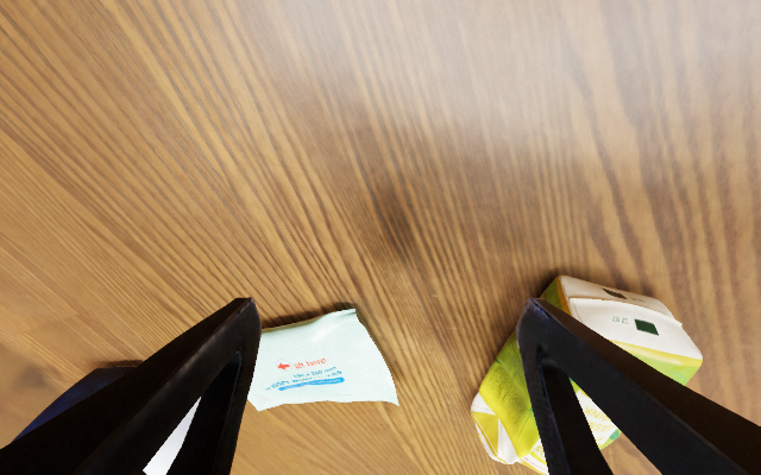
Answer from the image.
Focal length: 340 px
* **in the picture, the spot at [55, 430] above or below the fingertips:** Below
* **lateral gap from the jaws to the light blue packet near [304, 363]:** 50mm left
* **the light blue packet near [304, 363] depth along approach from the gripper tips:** 59mm
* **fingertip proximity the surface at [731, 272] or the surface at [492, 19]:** The surface at [492, 19]
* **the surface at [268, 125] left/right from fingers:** 55mm left
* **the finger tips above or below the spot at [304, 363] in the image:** Above
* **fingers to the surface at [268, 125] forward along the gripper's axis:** 92mm
